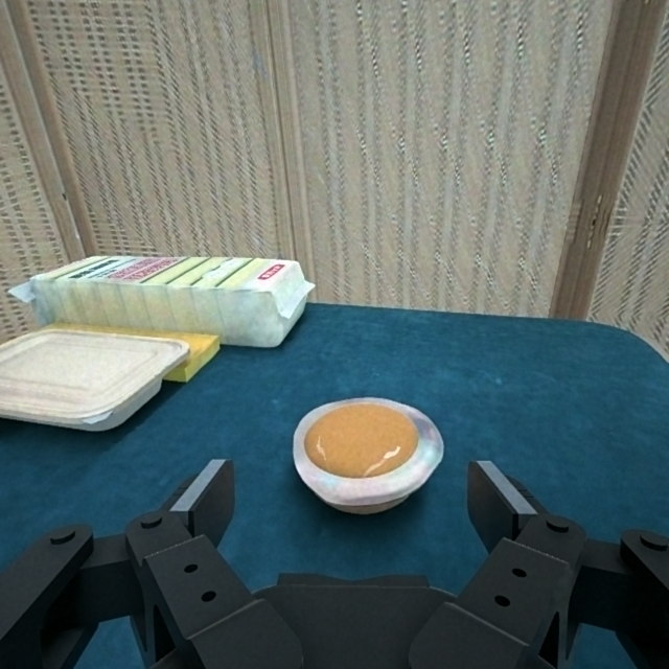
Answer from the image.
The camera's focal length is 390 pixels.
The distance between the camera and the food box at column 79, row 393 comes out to 11.8 inches.
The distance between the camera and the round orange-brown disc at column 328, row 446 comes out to 8.6 inches.
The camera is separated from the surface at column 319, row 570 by 7.7 inches.
